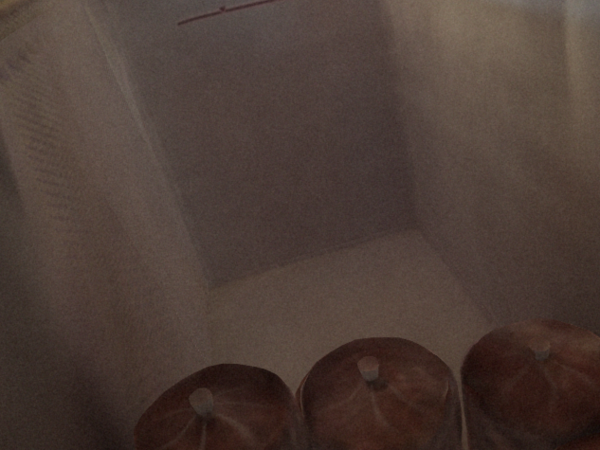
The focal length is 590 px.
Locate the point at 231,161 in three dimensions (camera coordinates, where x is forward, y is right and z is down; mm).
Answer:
(1117, -129, -120)

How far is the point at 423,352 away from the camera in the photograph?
0.490 meters

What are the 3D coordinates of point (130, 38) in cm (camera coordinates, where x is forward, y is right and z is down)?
(99.1, -28.4, -31.3)

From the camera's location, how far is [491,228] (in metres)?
0.832

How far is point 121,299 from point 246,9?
0.591m

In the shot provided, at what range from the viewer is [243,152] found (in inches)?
43.79

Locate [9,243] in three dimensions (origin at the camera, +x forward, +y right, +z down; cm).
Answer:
(40.7, -20.0, 1.3)

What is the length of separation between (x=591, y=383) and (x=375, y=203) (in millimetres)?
767

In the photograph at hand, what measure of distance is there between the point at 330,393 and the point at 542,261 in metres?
0.354

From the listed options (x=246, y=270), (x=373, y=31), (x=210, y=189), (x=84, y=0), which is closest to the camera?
(x=84, y=0)

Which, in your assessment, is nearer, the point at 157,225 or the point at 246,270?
the point at 157,225

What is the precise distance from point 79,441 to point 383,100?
2.782ft

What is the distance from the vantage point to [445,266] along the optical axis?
3.560 ft

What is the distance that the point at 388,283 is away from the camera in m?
1.083

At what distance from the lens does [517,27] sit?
0.595 meters

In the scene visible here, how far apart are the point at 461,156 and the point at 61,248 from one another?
591 mm

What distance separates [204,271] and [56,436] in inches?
32.13

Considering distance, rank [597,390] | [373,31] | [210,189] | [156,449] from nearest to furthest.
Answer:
[156,449]
[597,390]
[373,31]
[210,189]

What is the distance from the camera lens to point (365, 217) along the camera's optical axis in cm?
121.7

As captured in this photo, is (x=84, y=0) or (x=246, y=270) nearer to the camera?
(x=84, y=0)

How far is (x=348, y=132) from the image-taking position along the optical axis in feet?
3.697

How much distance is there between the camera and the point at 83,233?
564 mm

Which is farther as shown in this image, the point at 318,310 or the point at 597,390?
the point at 318,310
